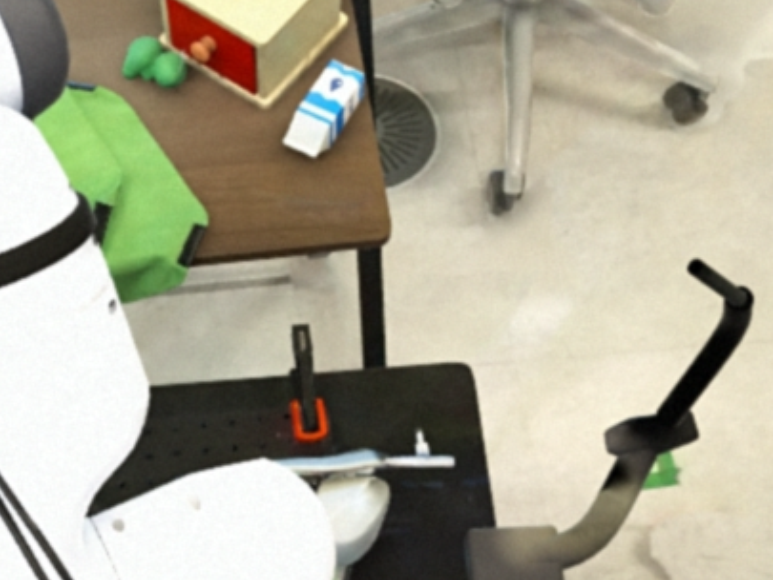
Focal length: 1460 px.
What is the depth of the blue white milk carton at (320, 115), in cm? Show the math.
Real span ≈ 10.7 cm
Edge pixels: (298, 150), (353, 68)
Span in pixels = √((353 - 298)² + (150 - 68)²) = 99 px
Distance = focal length × real span / span in pixels = 1460 × 10.7 / 99 = 157.8 cm
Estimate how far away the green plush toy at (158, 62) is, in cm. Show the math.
Real span ≈ 6.5 cm
Edge pixels: (126, 55), (186, 68)
Span in pixels = √((186 - 126)² + (68 - 55)²) = 61 px
Distance = focal length × real span / span in pixels = 1460 × 6.5 / 61 = 155.6 cm
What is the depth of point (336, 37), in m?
1.585
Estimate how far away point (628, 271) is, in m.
2.278
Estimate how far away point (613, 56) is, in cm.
248.7
